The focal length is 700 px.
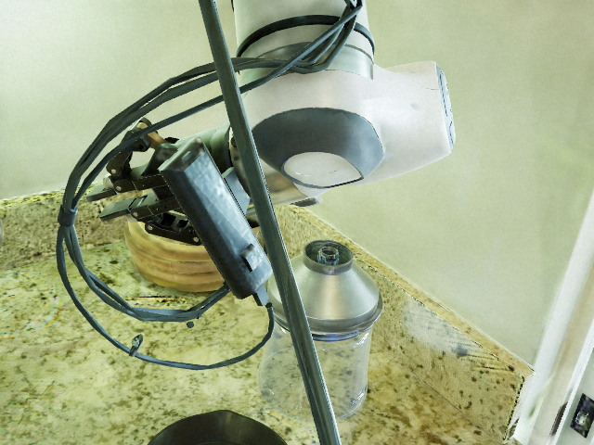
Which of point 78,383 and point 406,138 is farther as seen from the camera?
point 78,383

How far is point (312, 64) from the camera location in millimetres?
446

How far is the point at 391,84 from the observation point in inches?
18.93

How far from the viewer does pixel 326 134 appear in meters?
0.449

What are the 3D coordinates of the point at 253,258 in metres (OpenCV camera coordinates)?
(-0.035, 0.029, 0.564)

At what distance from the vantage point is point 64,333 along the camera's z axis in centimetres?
88.9

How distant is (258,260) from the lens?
569 mm

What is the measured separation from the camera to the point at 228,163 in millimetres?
587

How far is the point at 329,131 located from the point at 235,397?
467 millimetres

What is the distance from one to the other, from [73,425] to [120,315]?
0.201 metres

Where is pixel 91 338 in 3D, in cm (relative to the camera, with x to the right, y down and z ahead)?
(-26.1, 14.8, 88.5)

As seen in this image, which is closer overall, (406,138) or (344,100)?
(344,100)

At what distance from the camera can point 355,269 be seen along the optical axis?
0.767 m

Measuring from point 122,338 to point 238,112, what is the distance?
0.781m

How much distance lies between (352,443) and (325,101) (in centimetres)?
46.7

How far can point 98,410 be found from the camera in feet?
2.558

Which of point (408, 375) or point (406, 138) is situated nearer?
point (406, 138)

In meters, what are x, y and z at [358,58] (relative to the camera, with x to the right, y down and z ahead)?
(0.041, -0.109, 0.462)

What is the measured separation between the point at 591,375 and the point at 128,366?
566mm

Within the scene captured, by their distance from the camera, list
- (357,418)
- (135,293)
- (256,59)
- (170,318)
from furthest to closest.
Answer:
(135,293), (357,418), (170,318), (256,59)

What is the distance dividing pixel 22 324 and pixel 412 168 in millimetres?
592

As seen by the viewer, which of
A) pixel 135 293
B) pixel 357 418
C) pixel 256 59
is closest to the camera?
pixel 256 59

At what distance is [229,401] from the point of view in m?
0.813
